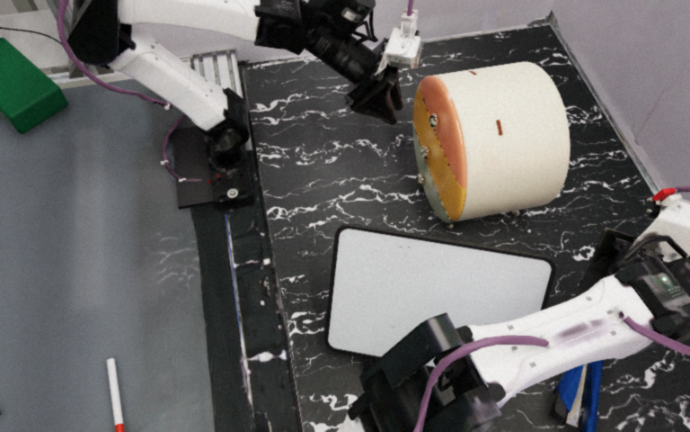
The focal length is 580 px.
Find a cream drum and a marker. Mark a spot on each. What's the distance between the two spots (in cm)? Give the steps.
Cream drum: pixel (495, 143), depth ≈ 82.9 cm
Marker: pixel (110, 370), depth ≈ 86.7 cm
Gap across the image ≈ 65.8 cm
Depth gap = 86.7 - 82.9 = 3.8 cm
Straight-line distance = √(gap across the image² + depth gap²) = √(65.8² + 3.8²) = 65.9 cm
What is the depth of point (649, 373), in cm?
88.7
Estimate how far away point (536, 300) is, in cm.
79.0
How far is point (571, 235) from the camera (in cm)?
101.4
